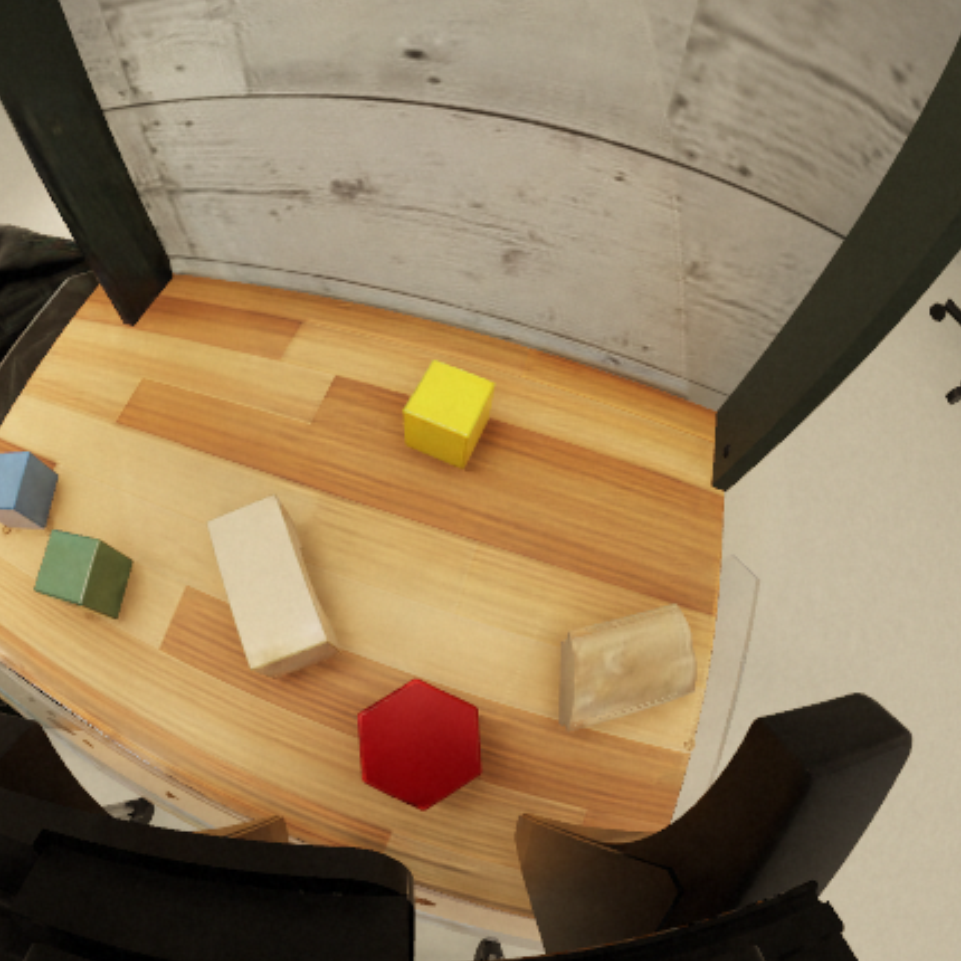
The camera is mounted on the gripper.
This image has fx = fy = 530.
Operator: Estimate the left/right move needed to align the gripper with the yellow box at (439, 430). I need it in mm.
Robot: 15 mm right
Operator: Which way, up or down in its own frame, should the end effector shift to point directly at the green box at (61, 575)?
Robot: Up
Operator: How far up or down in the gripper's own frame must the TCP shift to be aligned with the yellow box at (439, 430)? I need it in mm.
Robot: 100 mm up
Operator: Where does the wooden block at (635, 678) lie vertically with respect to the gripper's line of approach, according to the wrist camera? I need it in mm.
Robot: 23 mm up
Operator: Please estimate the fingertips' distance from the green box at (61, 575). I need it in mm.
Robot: Roughly 163 mm
